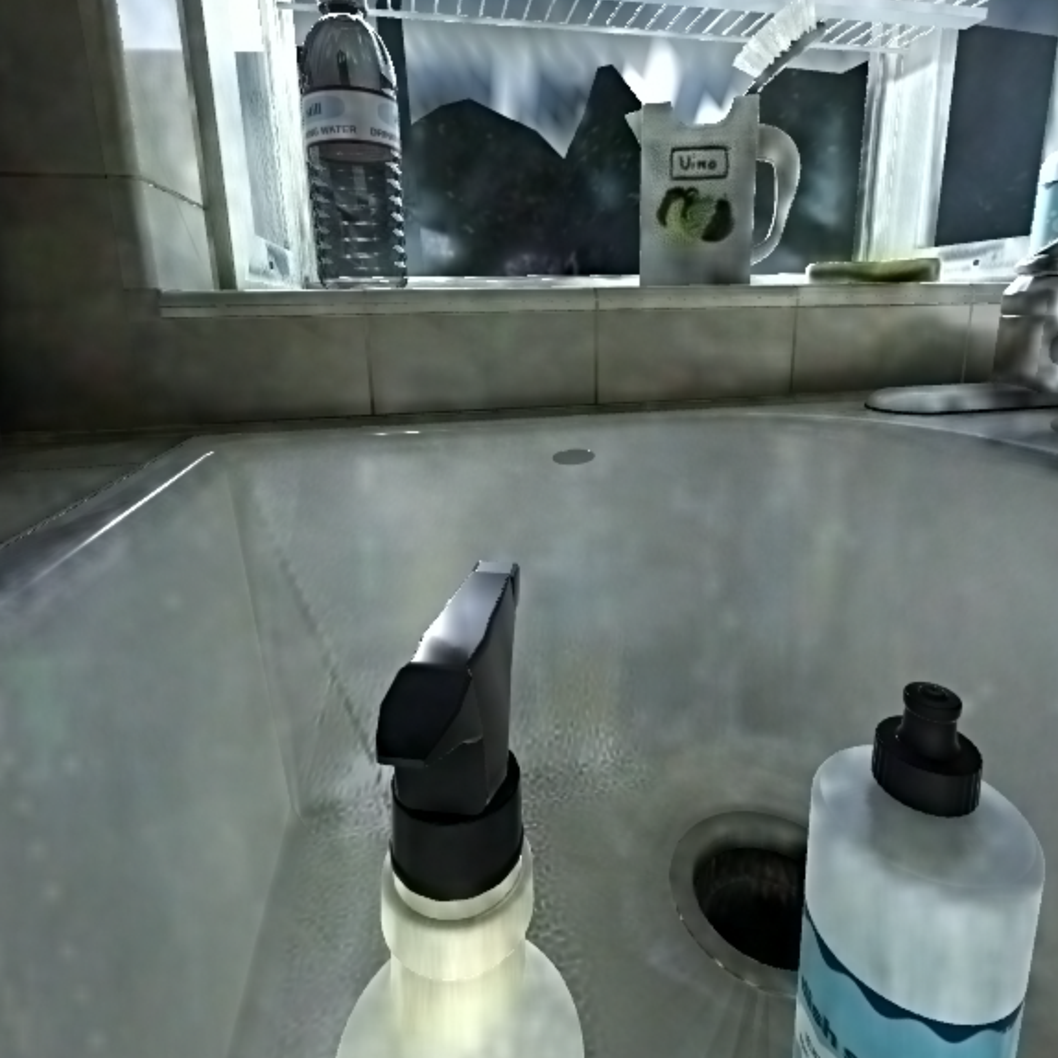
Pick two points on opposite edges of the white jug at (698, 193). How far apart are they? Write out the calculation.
Actual size ≈ 15.7 cm
Edge pixels: (641, 198), (797, 185)
Apparent size = √((797 - 641)² + (198 - 185)²) = 157 px
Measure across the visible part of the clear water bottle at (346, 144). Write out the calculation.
Actual size ≈ 6.1 cm
Edge pixels: (306, 148), (399, 141)
Apparent size = √((399 - 306)² + (148 - 141)²) = 93 px
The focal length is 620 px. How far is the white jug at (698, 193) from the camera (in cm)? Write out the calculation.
Distance = focal length × actual size / apparent size = 620 × 15.7 / 157 = 62.0 cm
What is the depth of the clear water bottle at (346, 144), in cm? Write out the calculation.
Distance = focal length × actual size / apparent size = 620 × 6.1 / 93 = 40.7 cm
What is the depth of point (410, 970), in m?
0.148
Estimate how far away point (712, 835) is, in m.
0.388
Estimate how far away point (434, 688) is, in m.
0.125
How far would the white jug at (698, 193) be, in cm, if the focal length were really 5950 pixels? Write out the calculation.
Distance = focal length × actual size / apparent size = 5950 × 15.7 / 157 = 595.0 cm
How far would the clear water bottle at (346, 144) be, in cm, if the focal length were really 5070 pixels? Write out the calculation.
Distance = focal length × actual size / apparent size = 5070 × 6.1 / 93 = 332.5 cm
